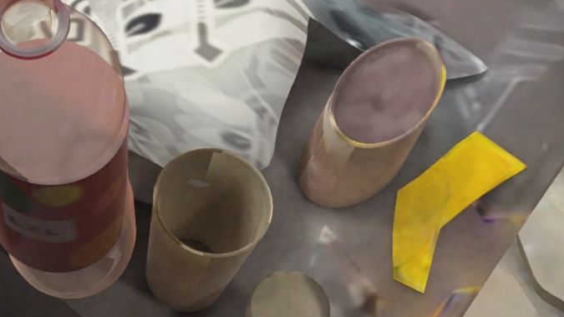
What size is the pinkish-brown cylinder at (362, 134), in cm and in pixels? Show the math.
True size ≈ 12.5 cm
Edges: (322, 205), (418, 38)
Apparent size = √((418 − 322)² + (205 − 38)²) = 193 px
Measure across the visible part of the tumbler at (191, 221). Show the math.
True size ≈ 6.5 cm
Edges: (153, 194), (244, 260)
Apparent size = √((244 − 153)² + (260 − 194)²) = 112 px
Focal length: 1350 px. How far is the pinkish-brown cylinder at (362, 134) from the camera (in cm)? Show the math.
Depth = focal length × true size ÷ apparent size = 1350 × 12.5 ÷ 193 = 87.4 cm
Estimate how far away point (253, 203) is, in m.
0.787
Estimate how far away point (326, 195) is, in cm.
88.7
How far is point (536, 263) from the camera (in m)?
1.531
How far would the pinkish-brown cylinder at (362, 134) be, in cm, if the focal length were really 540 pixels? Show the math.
Depth = focal length × true size ÷ apparent size = 540 × 12.5 ÷ 193 = 35.0 cm
